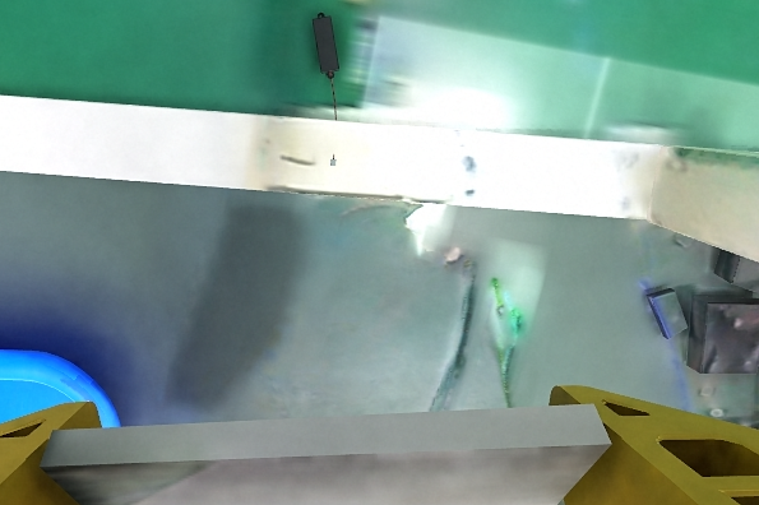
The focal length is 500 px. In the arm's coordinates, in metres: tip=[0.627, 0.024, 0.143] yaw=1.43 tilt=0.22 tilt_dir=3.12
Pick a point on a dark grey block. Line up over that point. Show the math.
Dark grey block: at (735, 328)
Where the gripper would land: (328, 212)
Gap right in the image ≈ 0.207 m
Gap up in the image ≈ -0.065 m
Image right, in the arm's axes = (cos(yaw), sin(yaw)) = (cos(1.43), sin(1.43)) = (0.140, 0.990)
Image up, in the arm's axes = (-sin(yaw), cos(yaw)) = (-0.990, 0.140)
Move = gap right * image right + gap up * image up = 0.207 * (0.140, 0.990) + (-0.065) * (-0.990, 0.140) = (0.093, 0.196) m
New position = tip + move = (0.627, 0.024) + (0.093, 0.196) = (0.720, 0.220) m
Length of the move = sqrt(0.093^2 + 0.196^2) = 0.217 m
Lined up already (within 0.02 m)? 0.217 >= 0.02, so no
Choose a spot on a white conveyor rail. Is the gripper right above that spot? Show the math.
White conveyor rail: at (408, 167)
Where the gripper would land: (328, 212)
Gap right in the image ≈ 0.042 m
Gap up in the image ≈ 0.023 m
Image right, in the arm's axes = (cos(yaw), sin(yaw)) = (cos(1.43), sin(1.43)) = (0.140, 0.990)
Image up, in the arm's axes = (-sin(yaw), cos(yaw)) = (-0.990, 0.140)
Move = gap right * image right + gap up * image up = 0.042 * (0.140, 0.990) + 0.023 * (-0.990, 0.140) = (-0.017, 0.045) m
New position = tip + move = (0.627, 0.024) + (-0.017, 0.045) = (0.610, 0.069) m
Length of the move = sqrt((-0.017)^2 + 0.045^2) = 0.048 m
Lined up (within 0.02 m)? 0.048 >= 0.02, so no
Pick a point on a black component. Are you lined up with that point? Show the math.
Black component: at (325, 38)
Where the gripper would land: (328, 212)
Gap right in the image ≈ 0.002 m
Gap up in the image ≈ 0.087 m
Image right, in the arm's axes = (cos(yaw), sin(yaw)) = (cos(1.43), sin(1.43)) = (0.140, 0.990)
Image up, in the arm's axes = (-sin(yaw), cos(yaw)) = (-0.990, 0.140)
Move = gap right * image right + gap up * image up = 0.002 * (0.140, 0.990) + 0.087 * (-0.990, 0.140) = (-0.086, 0.014) m
New position = tip + move = (0.627, 0.024) + (-0.086, 0.014) = (0.541, 0.038) m
Length of the move = sqrt((-0.086)^2 + 0.014^2) = 0.087 m
Lined up (within 0.02 m)? 0.087 >= 0.02, so no
